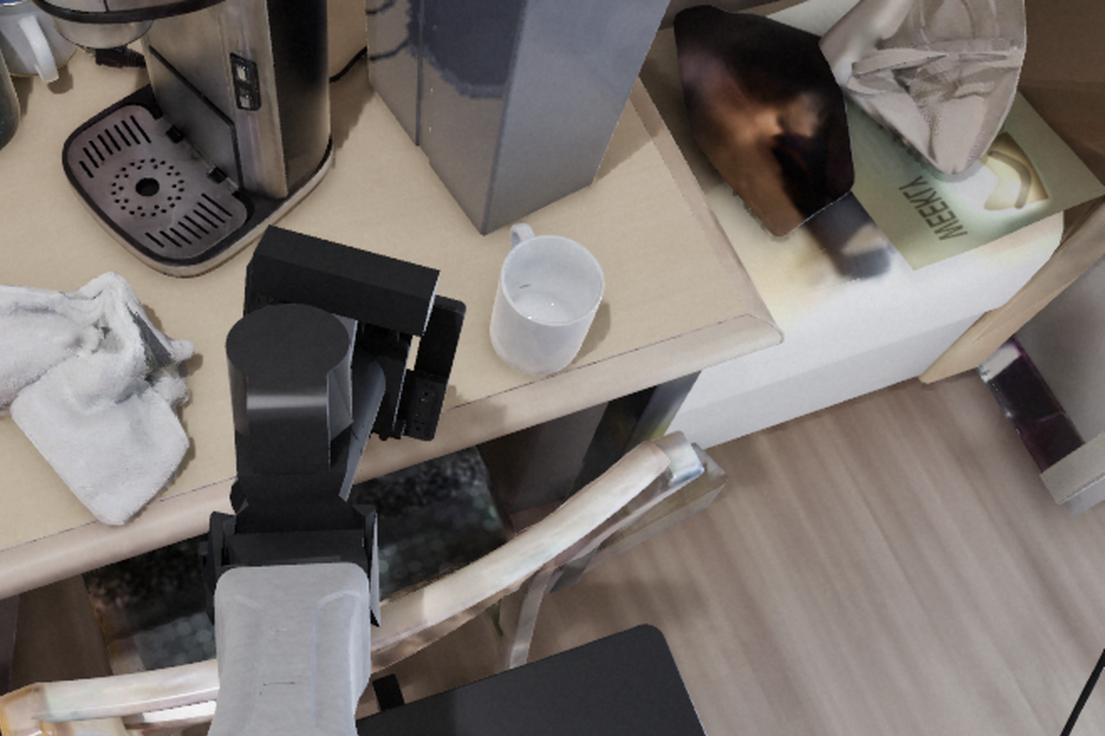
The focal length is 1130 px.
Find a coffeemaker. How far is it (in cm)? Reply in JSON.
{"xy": [245, 41], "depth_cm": 74.1}
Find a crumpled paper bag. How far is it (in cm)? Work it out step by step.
Location: (936, 84)
Endpoints: (840, 87), (1016, 87)
Span in pixels = 1016 - 840 = 176 px
Physical span ≈ 21.0 cm
Depth = focal length · physical span / span in pixels = 1130 · 21.0 / 176 = 134.8 cm
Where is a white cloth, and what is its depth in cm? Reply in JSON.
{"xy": [56, 352], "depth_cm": 79.5}
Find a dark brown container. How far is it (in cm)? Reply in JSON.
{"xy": [797, 103], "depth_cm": 135.6}
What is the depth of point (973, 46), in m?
1.259
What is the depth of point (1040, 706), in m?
1.602
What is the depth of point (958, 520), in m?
1.716
